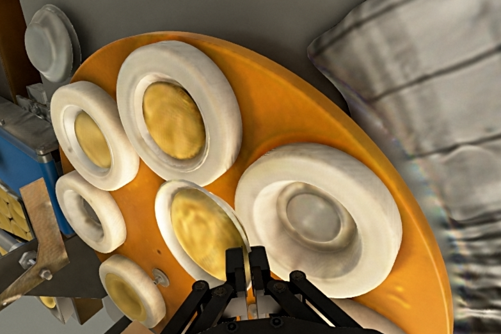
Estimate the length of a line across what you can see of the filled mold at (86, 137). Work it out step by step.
Actual size ≈ 6.7 cm
Edge pixels: (70, 105), (103, 171)
Apparent size = √((103 − 70)² + (171 − 105)²) = 74 px
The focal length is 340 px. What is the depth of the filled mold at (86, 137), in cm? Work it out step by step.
Distance from the camera = focal length × actual size / apparent size = 340 × 6.7 / 74 = 30.8 cm
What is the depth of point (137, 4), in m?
0.306
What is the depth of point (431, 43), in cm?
18.5
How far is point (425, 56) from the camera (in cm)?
18.9
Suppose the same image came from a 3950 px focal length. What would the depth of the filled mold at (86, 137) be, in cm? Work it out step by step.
Distance from the camera = focal length × actual size / apparent size = 3950 × 6.7 / 74 = 357.6 cm
